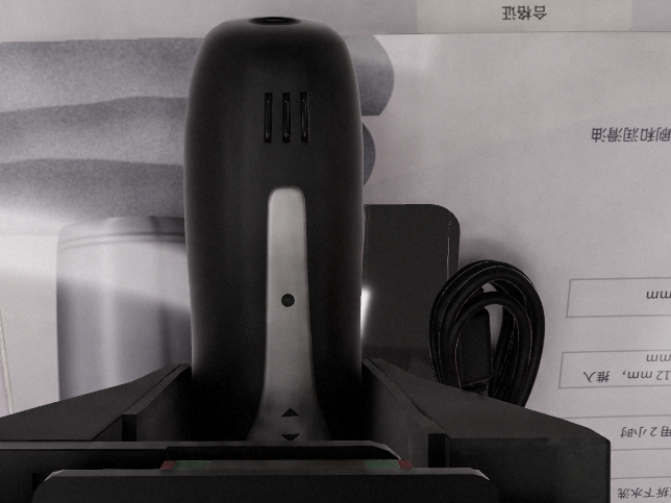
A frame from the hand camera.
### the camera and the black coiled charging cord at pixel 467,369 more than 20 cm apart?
yes

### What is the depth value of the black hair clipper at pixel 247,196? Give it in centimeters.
16.0

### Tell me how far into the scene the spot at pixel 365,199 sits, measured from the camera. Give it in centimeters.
23.7

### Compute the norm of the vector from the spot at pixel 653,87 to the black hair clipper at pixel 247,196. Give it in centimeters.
11.7

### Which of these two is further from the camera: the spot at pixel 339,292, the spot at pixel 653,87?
spot at pixel 653,87

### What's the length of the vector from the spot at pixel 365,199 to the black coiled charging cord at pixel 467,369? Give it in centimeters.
4.9

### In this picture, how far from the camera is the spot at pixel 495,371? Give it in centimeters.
25.1

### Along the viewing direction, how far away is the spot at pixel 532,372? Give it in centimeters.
24.0

